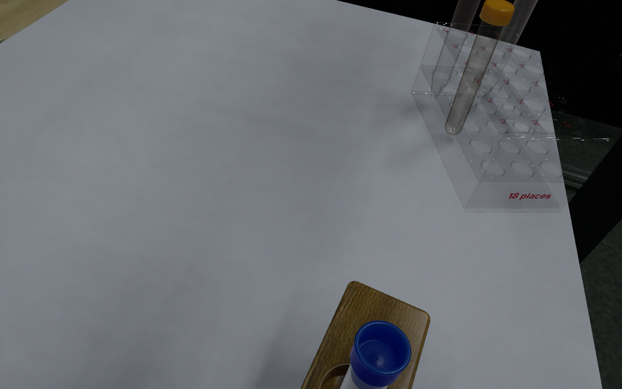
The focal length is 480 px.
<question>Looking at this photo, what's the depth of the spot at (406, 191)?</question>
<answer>around 36.1 centimeters</answer>
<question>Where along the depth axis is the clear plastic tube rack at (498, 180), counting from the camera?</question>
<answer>around 33.0 centimeters</answer>
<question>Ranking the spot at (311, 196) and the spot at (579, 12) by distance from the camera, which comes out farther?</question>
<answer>the spot at (579, 12)</answer>
